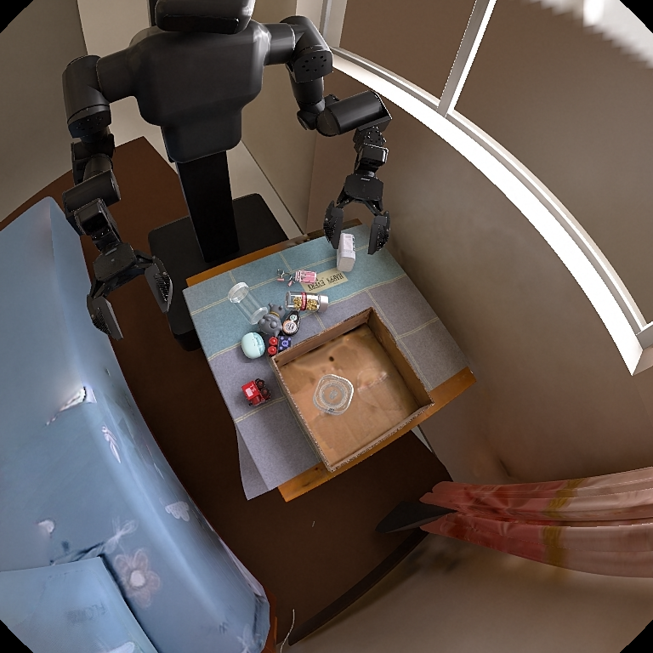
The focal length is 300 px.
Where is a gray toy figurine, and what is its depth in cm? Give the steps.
Pixel: (270, 322)
Endpoints: (267, 334), (276, 304)
Span in pixels = sqrt((276 - 267)^2 + (334 - 304)^2) = 31 px
Actual span ≈ 7.0 cm
Depth = focal length * actual span / span in pixels = 300 * 7.0 / 31 = 67.7 cm
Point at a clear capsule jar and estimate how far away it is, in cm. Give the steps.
Pixel: (308, 301)
Endpoints: (284, 300), (319, 302)
Span in pixels = sqrt((319 - 284)^2 + (302 - 300)^2) = 35 px
Actual span ≈ 7.9 cm
Depth = focal length * actual span / span in pixels = 300 * 7.9 / 35 = 67.7 cm
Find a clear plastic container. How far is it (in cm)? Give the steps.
Pixel: (336, 399)
Endpoints: (327, 413), (339, 376)
Span in pixels = sqrt((339 - 327)^2 + (413 - 376)^2) = 39 px
Actual span ≈ 7.7 cm
Depth = focal length * actual span / span in pixels = 300 * 7.7 / 39 = 59.2 cm
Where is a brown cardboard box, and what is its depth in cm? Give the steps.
Pixel: (369, 420)
Endpoints: (321, 331), (383, 440)
Span in pixels = sqrt((383 - 321)^2 + (440 - 331)^2) = 125 px
Actual span ≈ 25.2 cm
Depth = focal length * actual span / span in pixels = 300 * 25.2 / 125 = 60.5 cm
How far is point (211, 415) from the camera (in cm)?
109.7
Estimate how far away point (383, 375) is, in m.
0.650
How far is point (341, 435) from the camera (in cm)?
58.3
